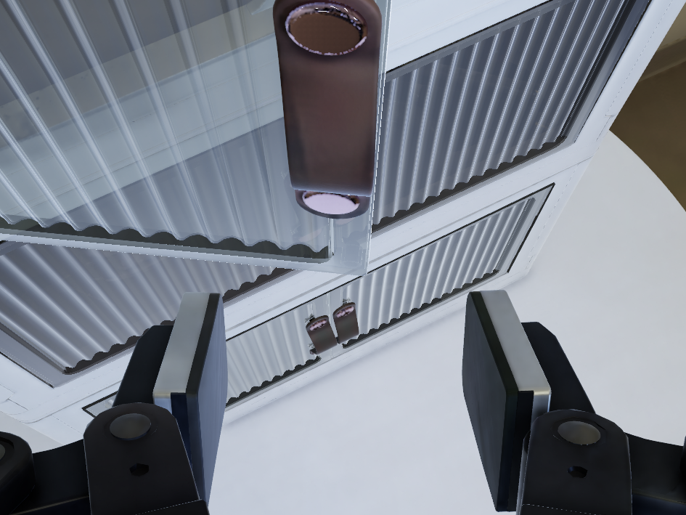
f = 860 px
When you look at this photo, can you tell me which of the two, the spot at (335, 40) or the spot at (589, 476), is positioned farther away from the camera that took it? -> The spot at (335, 40).
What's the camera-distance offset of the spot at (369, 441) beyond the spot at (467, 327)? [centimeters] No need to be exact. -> 69 cm.
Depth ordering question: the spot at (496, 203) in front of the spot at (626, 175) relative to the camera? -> Yes.
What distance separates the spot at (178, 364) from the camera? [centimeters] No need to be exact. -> 13 cm.
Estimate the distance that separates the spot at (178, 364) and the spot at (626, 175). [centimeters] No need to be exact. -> 89 cm.
